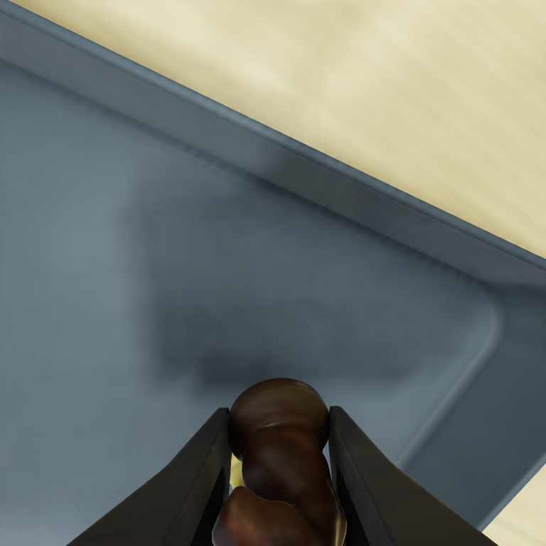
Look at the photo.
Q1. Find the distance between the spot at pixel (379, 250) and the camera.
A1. Roughly 127 millimetres from the viewpoint.

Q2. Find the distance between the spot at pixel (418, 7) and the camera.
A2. Roughly 105 millimetres from the viewpoint.

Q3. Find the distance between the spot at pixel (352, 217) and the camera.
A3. Roughly 119 millimetres from the viewpoint.

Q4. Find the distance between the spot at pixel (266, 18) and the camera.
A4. Roughly 105 millimetres from the viewpoint.

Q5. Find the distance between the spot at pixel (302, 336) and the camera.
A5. Roughly 139 millimetres from the viewpoint.

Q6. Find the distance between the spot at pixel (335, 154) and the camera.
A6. Roughly 119 millimetres from the viewpoint.

